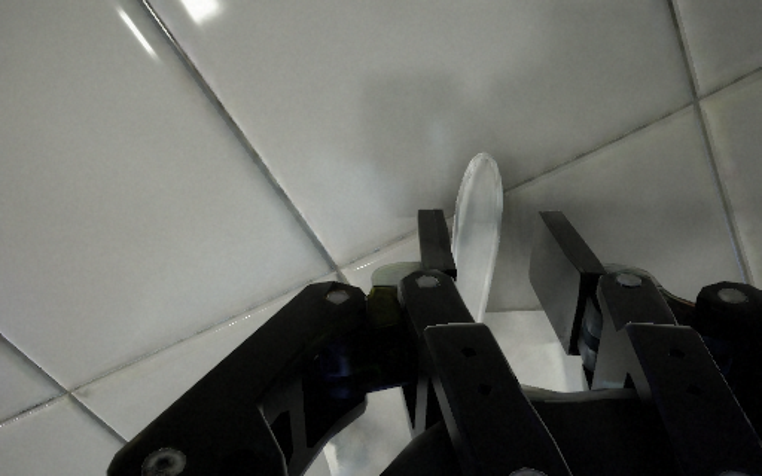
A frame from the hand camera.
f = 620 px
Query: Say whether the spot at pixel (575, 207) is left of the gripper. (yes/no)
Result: no
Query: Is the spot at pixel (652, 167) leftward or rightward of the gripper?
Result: right
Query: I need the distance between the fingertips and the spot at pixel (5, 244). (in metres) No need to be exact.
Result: 0.14
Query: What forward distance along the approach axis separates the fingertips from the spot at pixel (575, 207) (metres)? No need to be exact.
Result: 0.01
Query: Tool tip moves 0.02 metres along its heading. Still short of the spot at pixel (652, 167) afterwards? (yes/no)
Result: no
